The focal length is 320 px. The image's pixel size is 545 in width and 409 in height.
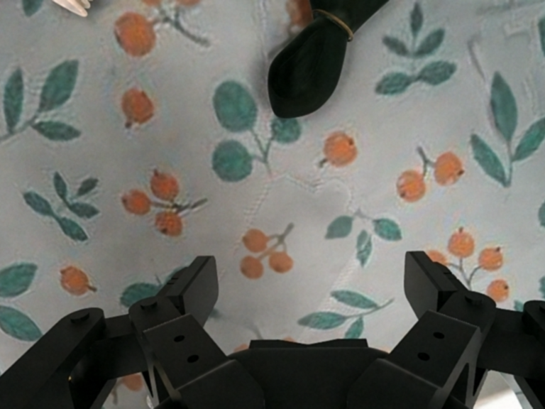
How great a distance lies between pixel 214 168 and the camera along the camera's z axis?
9.64 inches

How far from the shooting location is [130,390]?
11.81 inches

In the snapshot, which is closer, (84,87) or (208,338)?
(208,338)

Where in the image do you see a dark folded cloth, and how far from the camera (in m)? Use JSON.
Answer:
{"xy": [288, 76], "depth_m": 0.194}

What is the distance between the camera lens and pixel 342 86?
223 mm

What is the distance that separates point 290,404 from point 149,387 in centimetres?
5.3

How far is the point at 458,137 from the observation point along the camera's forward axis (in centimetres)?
22.1

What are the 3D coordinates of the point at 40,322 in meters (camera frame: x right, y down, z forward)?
(-0.196, 0.100, 0.292)

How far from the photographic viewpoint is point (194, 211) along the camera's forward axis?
0.833 ft

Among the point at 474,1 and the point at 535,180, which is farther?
the point at 535,180

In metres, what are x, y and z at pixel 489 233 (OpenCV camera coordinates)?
(0.167, 0.022, 0.232)

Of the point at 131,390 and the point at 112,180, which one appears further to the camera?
the point at 131,390

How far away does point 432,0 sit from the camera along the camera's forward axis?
20.4 cm

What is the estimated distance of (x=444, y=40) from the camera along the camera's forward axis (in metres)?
0.21

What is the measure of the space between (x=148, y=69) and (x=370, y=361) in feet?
0.77

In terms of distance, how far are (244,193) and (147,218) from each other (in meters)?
0.08

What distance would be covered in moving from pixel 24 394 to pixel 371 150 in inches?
8.49

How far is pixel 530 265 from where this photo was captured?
235 millimetres
